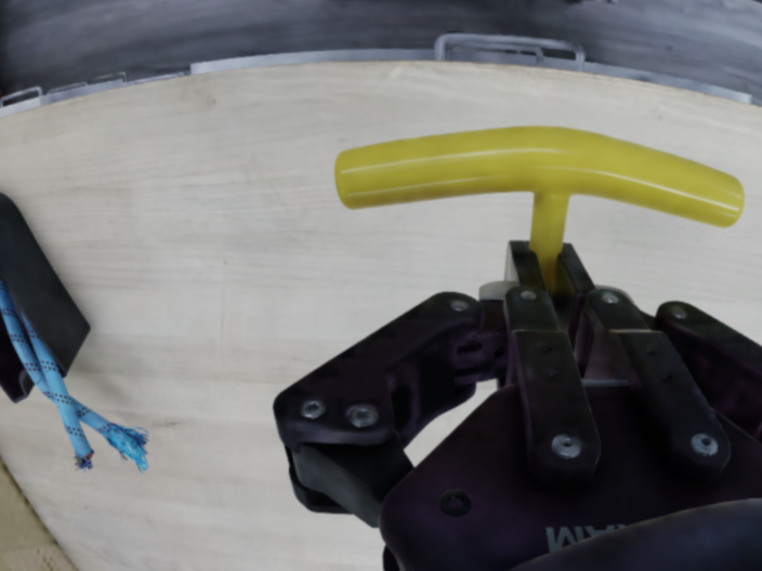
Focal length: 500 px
**How much space is there between your fingertips and the blue rope near <119, 433>, in centimeters?**
35.2

